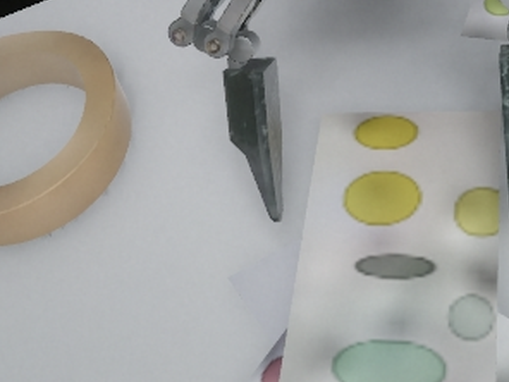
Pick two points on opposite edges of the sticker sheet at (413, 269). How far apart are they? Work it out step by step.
True size ≈ 7.2 cm
Edges: (297, 266), (498, 272)
Size in pixels = √((498 − 297)² + (272 − 266)²) = 201 px
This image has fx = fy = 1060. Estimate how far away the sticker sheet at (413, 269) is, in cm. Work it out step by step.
Distance from the camera = focal length × true size / size in pixels = 1060 × 7.2 / 201 = 38.0 cm
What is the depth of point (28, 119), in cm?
48.5
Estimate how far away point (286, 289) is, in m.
0.391
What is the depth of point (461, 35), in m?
0.448
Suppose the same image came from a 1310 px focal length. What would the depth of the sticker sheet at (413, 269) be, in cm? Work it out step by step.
Distance from the camera = focal length × true size / size in pixels = 1310 × 7.2 / 201 = 46.9 cm
